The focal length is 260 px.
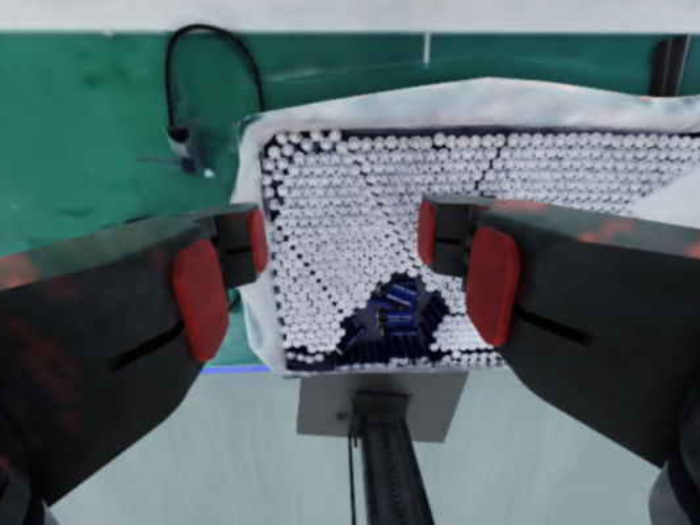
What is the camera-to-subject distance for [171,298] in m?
0.062

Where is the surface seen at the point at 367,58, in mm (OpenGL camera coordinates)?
(15, 181, -227)

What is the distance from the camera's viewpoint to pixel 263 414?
53.21 inches

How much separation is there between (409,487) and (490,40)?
85.4cm

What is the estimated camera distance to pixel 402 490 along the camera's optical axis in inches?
24.64

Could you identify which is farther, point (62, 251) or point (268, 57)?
point (268, 57)

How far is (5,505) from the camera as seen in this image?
3.2 centimetres

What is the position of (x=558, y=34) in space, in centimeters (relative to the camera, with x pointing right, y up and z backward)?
(18.4, 20.2, -22.9)

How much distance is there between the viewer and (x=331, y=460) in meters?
1.493

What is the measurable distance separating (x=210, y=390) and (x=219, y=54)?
1470 millimetres

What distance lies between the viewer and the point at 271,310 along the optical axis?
251 millimetres

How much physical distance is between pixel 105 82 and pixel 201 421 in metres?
1.615

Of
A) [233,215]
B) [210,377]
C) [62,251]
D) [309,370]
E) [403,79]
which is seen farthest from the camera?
[210,377]

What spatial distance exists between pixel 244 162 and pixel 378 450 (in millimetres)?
800

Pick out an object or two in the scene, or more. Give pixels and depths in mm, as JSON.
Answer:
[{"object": "black plastic strip", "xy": [663, 62], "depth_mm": 235}]

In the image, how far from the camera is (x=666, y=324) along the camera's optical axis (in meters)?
0.045

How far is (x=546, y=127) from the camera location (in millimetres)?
215

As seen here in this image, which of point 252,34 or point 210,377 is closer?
point 252,34
